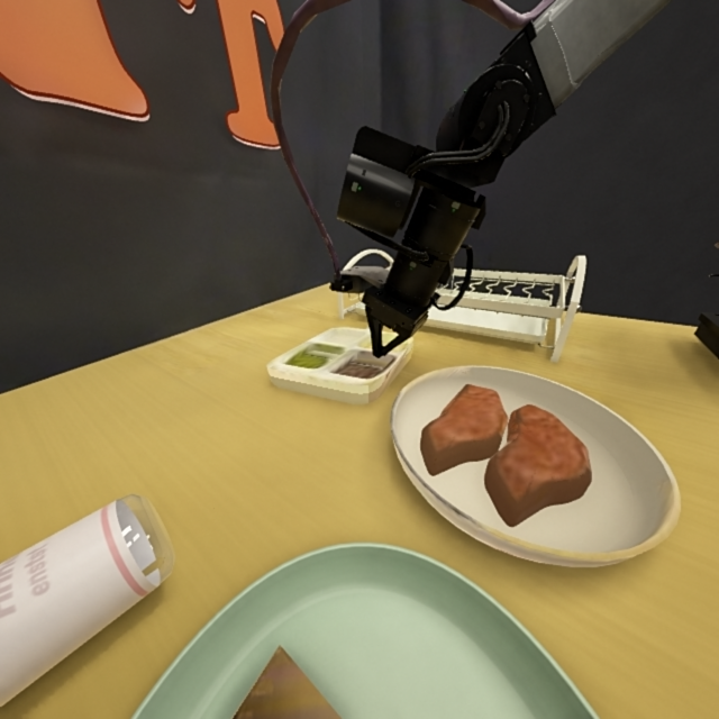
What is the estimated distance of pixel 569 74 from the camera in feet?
0.613

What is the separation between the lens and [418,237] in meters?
0.249

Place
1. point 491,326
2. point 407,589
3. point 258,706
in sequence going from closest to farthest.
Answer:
point 258,706 < point 407,589 < point 491,326

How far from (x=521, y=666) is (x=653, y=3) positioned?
410 millimetres

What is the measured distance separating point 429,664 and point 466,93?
0.356 m

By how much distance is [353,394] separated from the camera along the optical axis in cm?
31.7

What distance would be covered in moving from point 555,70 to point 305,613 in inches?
15.55

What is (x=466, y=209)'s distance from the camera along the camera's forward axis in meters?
0.227

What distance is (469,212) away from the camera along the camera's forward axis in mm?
230

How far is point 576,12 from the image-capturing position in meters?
0.176

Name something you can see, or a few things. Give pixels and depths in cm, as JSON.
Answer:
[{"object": "white dish rack", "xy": [557, 345], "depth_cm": 38.0}, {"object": "bottle", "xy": [57, 588], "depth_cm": 12.8}, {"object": "white divided tray", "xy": [328, 370], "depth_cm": 34.6}]

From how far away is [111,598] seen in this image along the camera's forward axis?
0.138 m

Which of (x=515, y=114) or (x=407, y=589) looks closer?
(x=407, y=589)

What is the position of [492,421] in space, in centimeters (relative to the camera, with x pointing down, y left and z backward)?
(6.0, -12.7, -24.9)

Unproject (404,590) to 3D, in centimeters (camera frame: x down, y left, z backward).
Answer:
(14.0, -2.8, -15.8)

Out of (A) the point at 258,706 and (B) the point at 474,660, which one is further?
(B) the point at 474,660

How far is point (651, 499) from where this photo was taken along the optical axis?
0.608ft
